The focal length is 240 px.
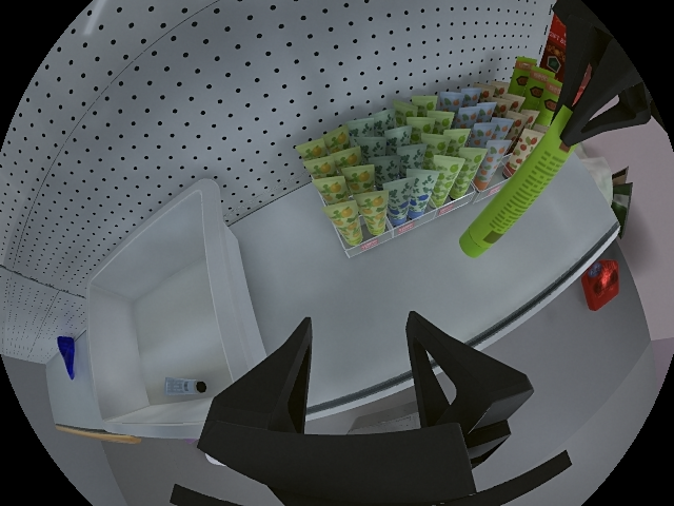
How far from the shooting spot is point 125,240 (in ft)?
1.029

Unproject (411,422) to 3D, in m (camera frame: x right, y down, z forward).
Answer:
(0.324, 0.738, 0.844)

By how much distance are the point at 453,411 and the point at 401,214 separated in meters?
0.254

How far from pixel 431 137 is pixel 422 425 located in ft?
0.911

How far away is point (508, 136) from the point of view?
26.8 centimetres

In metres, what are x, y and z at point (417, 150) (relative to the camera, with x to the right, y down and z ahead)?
(0.092, -0.117, 0.249)

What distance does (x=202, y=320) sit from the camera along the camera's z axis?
359 mm

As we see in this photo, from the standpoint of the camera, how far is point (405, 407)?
97.2cm

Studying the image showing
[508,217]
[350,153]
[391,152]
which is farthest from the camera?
[391,152]

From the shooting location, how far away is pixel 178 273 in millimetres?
405

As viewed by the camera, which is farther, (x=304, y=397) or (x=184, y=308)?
(x=184, y=308)

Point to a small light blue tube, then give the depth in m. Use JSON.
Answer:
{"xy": [180, 385], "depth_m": 0.308}

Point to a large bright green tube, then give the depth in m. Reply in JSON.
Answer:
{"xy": [550, 146], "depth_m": 0.099}

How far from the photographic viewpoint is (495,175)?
32.9 centimetres

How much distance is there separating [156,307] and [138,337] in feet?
0.326

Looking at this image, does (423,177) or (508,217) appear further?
(423,177)

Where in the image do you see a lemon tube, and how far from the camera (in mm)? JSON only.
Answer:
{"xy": [328, 188], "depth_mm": 265}

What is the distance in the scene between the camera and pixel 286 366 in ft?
0.251

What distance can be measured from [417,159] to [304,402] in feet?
0.875

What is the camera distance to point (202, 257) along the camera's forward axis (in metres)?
0.400

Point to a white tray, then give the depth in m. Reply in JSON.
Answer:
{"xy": [187, 300], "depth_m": 0.379}
